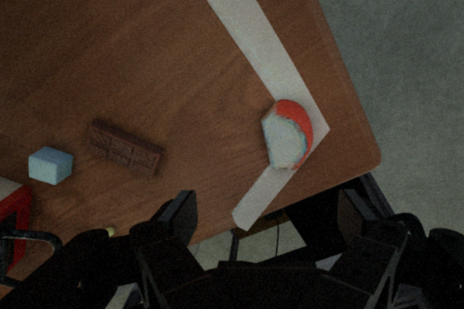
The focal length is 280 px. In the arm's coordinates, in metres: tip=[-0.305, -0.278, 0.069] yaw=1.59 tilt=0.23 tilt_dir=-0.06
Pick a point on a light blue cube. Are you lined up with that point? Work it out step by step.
Light blue cube: at (52, 163)
Spot straight below the gripper: (269, 133)
Gap right in the picture ≈ -0.194 m
Gap up in the picture ≈ -0.023 m
Picture right, in the arm's axes = (cos(yaw), sin(yaw)) = (cos(1.59), sin(1.59)) = (-0.019, 1.000)
Picture up, in the arm's axes = (-sin(yaw), cos(yaw)) = (-1.000, -0.019)
Move = gap right × picture right + gap up × picture up = -0.194 × (-0.019, 1.000) + (-0.023) × (-1.000, -0.019) = (0.027, -0.194) m
Goal = tip + move = (-0.305, -0.278) + (0.027, -0.194) = (-0.278, -0.472) m
Length of the move = √(0.027² + (-0.194)²) = 0.196 m
Lined up (within 0.02 m)? 0.196 ≥ 0.02, so no
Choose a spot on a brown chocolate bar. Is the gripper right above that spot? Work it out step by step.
Brown chocolate bar: at (141, 158)
Spot straight below the gripper: (269, 133)
Gap right in the picture ≈ -0.116 m
Gap up in the picture ≈ -0.023 m
Picture right, in the arm's axes = (cos(yaw), sin(yaw)) = (cos(1.59), sin(1.59)) = (-0.019, 1.000)
Picture up, in the arm's axes = (-sin(yaw), cos(yaw)) = (-1.000, -0.019)
Move = gap right × picture right + gap up × picture up = -0.116 × (-0.019, 1.000) + (-0.023) × (-1.000, -0.019) = (0.025, -0.116) m
Goal = tip + move = (-0.305, -0.278) + (0.025, -0.116) = (-0.280, -0.394) m
Length of the move = √(0.025² + (-0.116)²) = 0.119 m
Lined up (within 0.02 m)? 0.119 ≥ 0.02, so no
